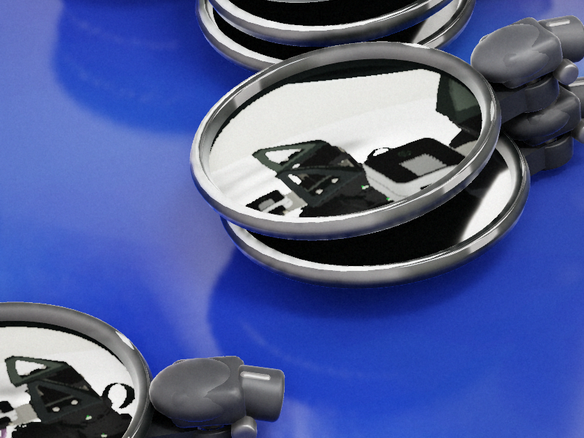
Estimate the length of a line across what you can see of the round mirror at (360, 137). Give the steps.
Physical span ≈ 9.8 cm
Opposite edges: (190, 172), (555, 99)
Apparent span = √((555 − 190)² + (172 − 99)²) = 372 px
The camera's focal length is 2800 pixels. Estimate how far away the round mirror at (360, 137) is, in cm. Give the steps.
Distance = focal length × physical span / apparent span = 2800 × 9.8 / 372 = 73.8 cm
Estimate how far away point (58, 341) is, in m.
0.68
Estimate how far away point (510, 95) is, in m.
0.73
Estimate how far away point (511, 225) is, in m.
0.71
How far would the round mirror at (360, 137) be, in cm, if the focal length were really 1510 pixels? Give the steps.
Distance = focal length × physical span / apparent span = 1510 × 9.8 / 372 = 39.8 cm
